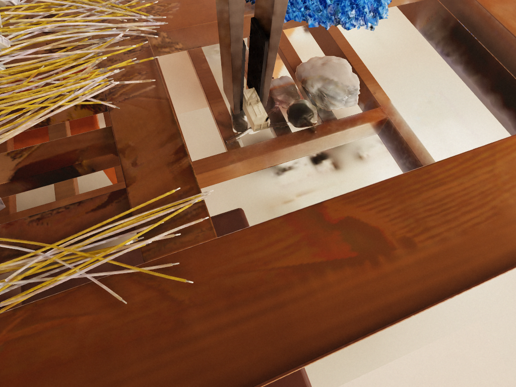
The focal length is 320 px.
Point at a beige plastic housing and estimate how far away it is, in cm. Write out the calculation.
Position in the image: (257, 109)
Opposite edges: (244, 89), (263, 129)
Span in the image = sqrt((263 - 244)**2 + (129 - 89)**2) = 44 px
Actual span ~ 2.9 cm
Distance from the camera = focal length * actual span / span in the image = 320 * 2.9 / 44 = 21.1 cm
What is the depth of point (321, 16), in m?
0.290
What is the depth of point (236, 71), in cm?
18.3
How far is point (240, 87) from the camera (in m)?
0.196
